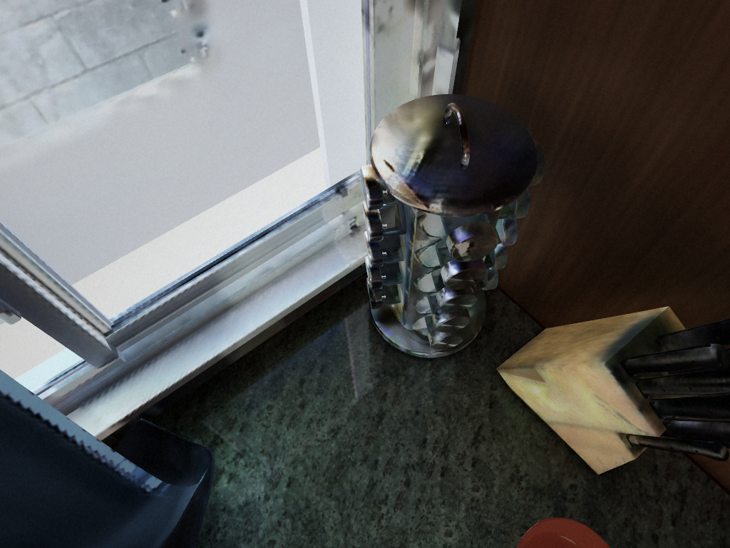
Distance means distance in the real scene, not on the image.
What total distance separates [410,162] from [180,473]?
487 millimetres

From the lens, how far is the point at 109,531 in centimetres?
46.0

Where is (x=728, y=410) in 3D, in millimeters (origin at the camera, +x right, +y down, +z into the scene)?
(297, 111, 385)

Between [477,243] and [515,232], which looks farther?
[515,232]

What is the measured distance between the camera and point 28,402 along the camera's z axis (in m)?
0.349

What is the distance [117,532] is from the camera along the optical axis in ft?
1.547

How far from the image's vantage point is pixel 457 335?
2.055ft

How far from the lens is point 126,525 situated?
476mm

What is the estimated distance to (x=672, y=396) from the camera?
47.2cm

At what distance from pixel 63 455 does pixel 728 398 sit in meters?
0.547

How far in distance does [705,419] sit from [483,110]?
35.6cm

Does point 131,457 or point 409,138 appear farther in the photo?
point 131,457

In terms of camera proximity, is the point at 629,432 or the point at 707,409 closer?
the point at 707,409

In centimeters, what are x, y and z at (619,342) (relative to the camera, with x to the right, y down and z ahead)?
(26.1, 7.0, 48.4)

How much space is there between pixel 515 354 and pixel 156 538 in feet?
1.674

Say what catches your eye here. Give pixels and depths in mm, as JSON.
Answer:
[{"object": "wooden knife block", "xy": [579, 404], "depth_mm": 542}]

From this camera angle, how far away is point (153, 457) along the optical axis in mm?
592

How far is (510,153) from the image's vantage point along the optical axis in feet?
1.496
